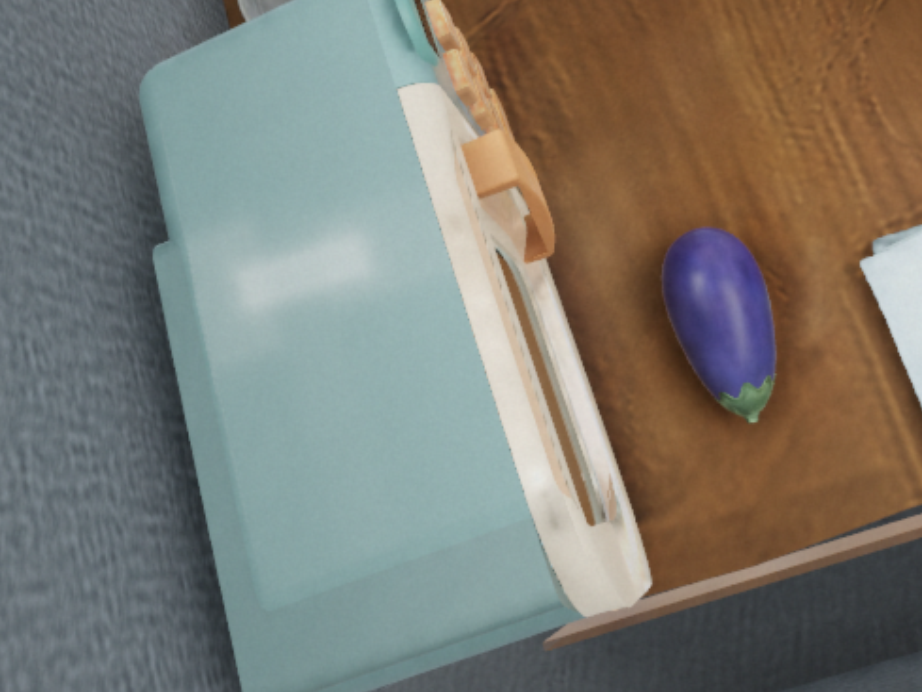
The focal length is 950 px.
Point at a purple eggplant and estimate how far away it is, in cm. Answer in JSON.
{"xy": [715, 327], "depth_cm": 35.2}
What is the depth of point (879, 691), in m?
0.463
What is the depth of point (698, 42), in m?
0.422
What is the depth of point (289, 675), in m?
0.259
